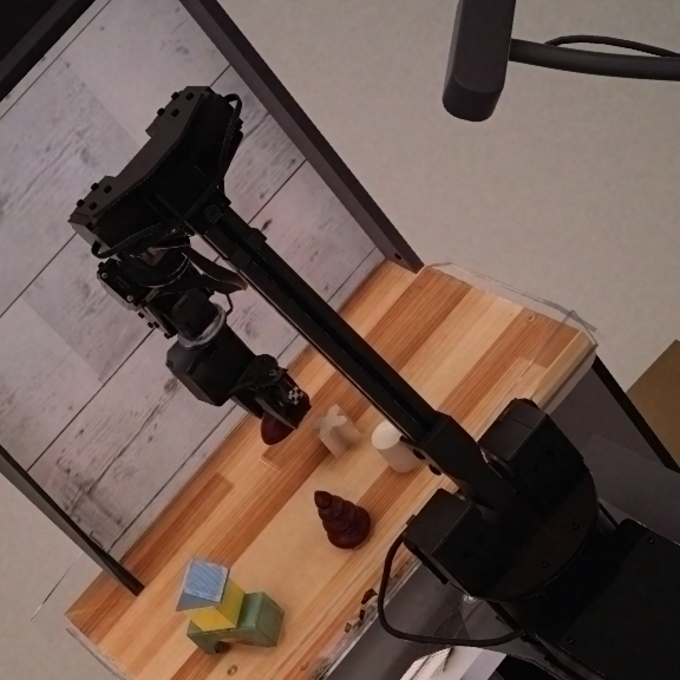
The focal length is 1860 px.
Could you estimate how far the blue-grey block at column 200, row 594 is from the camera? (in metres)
Somewhere near 1.28 m.
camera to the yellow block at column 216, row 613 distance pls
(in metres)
About 1.29 m from the camera.
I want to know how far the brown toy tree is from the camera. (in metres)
Around 1.31 m.
